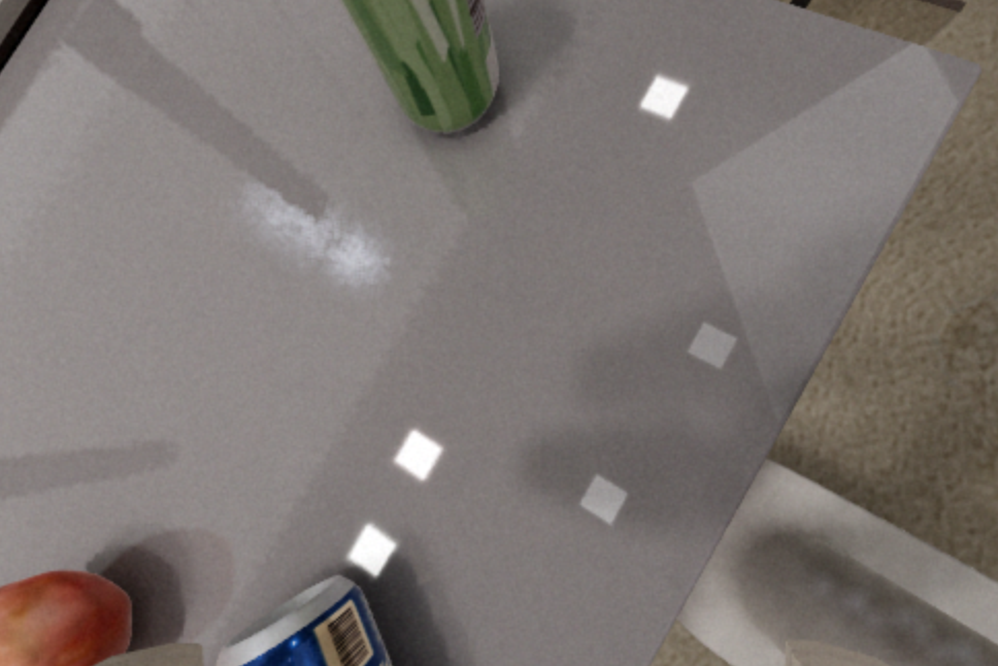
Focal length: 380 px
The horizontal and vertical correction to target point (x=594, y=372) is 5.2 centimeters right and 4.8 centimeters up.
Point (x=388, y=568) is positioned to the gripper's left.
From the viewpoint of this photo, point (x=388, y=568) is 21.4 centimeters away.
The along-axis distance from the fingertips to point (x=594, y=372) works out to 12.6 centimeters.
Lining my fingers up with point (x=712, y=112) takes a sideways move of 12.2 centimeters right.
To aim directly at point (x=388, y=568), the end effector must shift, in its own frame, down.
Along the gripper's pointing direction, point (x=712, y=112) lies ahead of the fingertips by 14.1 centimeters.
